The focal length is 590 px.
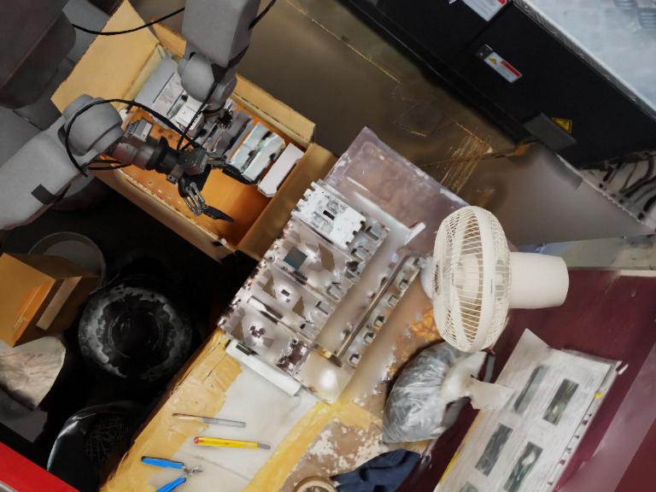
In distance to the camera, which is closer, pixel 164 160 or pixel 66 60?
pixel 164 160

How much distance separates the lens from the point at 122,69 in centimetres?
131.3

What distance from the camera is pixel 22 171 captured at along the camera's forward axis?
3.342ft

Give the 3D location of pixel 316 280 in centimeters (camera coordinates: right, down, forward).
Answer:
(-2.4, 7.2, 122.7)

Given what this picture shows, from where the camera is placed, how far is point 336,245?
4.053 ft

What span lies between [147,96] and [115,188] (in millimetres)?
233

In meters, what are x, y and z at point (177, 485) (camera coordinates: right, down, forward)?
(-0.311, 0.493, 1.218)

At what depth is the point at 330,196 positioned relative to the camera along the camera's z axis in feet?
3.96

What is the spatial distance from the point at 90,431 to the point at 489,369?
131.6 centimetres

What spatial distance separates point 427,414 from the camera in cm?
122.0

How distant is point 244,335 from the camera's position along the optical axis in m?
1.20

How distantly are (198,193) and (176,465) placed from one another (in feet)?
1.86

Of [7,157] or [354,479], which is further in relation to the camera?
[7,157]

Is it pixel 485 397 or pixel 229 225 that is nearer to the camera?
pixel 485 397

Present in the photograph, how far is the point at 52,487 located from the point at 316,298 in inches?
25.10

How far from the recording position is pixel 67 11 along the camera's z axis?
5.494 ft

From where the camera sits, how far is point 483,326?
0.99 m
